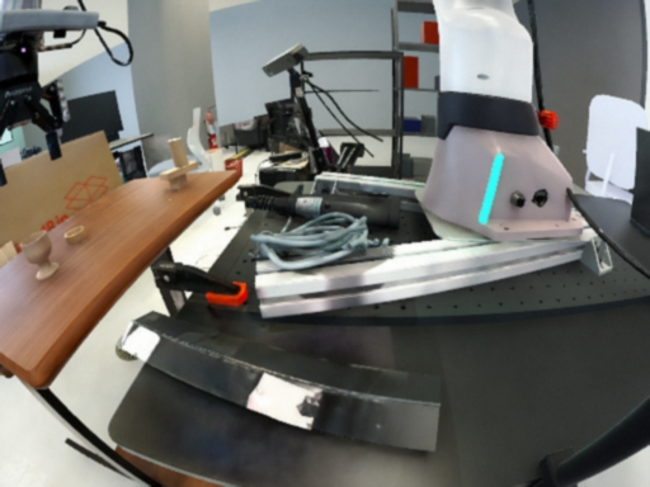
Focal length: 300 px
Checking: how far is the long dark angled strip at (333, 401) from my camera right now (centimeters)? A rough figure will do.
about 18 cm
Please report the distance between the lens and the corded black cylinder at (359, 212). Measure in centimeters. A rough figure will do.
about 40 cm
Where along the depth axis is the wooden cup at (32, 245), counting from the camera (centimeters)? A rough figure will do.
about 26 cm
